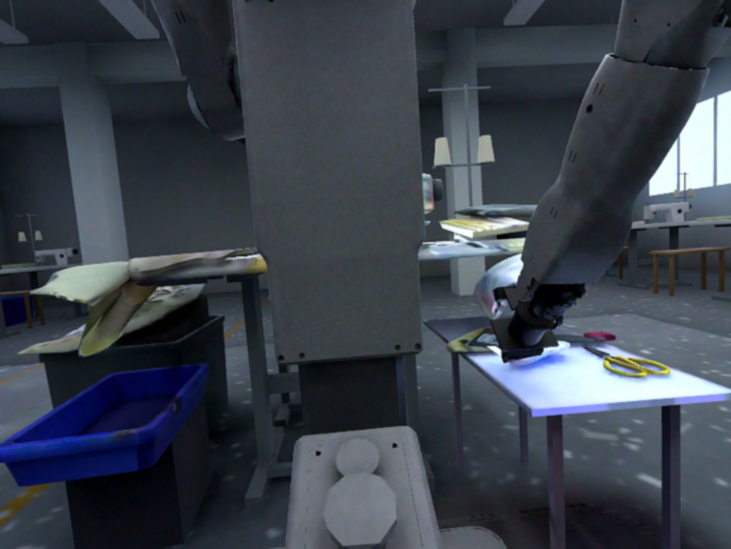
54 inches — is the marker at 611,336 closer than that to the camera? Answer in JSON.
Answer: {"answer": true}
At what distance from the camera does the yellow scissors at 630,364 appear in inches? Answer in JSON.
Answer: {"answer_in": 29.4}
Any idea how far the point at 248,333 is from the yellow scissors at 630,364 in inches? Answer in JSON.
Answer: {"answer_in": 42.2}
In this picture, how far from the camera is the point at 296,19 in inches? Answer in JSON.
Answer: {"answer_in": 15.0}
Check whether the point at 180,65 lies at a greater depth than the point at 720,408. Answer in JSON.
Answer: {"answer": false}
